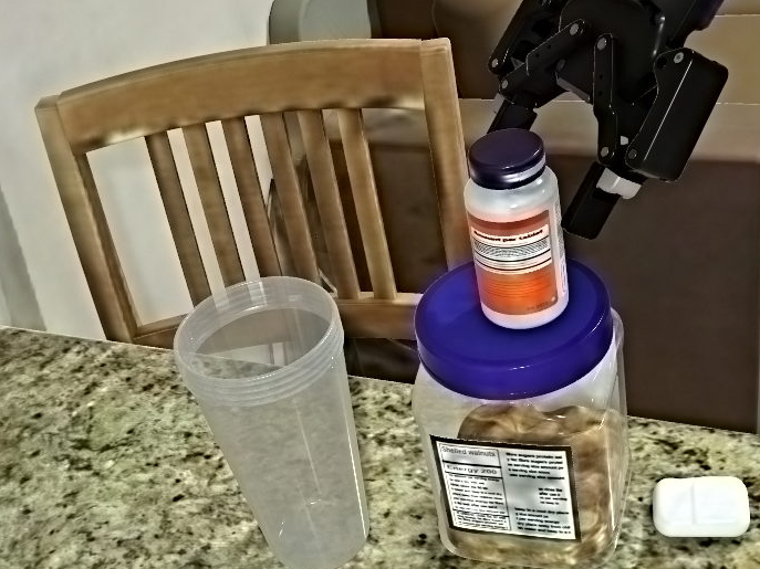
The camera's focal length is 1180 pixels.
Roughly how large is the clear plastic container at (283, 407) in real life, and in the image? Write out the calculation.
Physical size ≈ 19.6 cm
Edge pixels: (231, 286), (361, 546)
Size in pixels = √((361 - 231)² + (546 - 286)²) = 291 px
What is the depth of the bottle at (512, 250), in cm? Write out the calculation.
Physical size ≈ 5.0 cm
Edge pixels: (473, 257), (563, 243)
Size in pixels = √((563 - 473)² + (257 - 243)²) = 91 px
Depth = focal length × physical size / size in pixels = 1180 × 5.0 / 91 = 64.8 cm
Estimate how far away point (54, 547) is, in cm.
87.5
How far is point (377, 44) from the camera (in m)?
1.236
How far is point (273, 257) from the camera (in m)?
1.426
